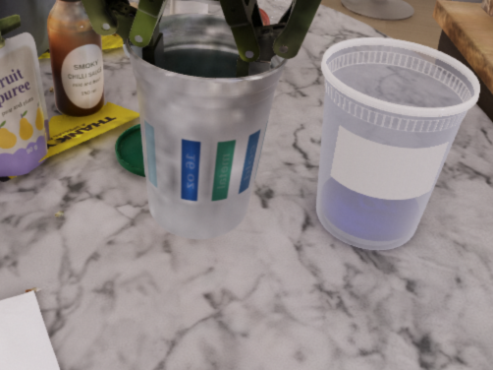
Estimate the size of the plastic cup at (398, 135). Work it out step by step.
Actual span ≈ 16.7 cm
Opposite edges: (394, 247), (402, 40)
Span in pixels = √((402 - 394)² + (247 - 40)²) = 207 px
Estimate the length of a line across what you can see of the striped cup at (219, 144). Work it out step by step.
Actual span ≈ 14.2 cm
Opposite edges: (201, 13), (232, 229)
Span in pixels = √((232 - 201)² + (229 - 13)²) = 218 px
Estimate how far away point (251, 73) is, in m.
0.34
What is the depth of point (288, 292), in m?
0.42
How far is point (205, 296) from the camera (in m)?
0.41
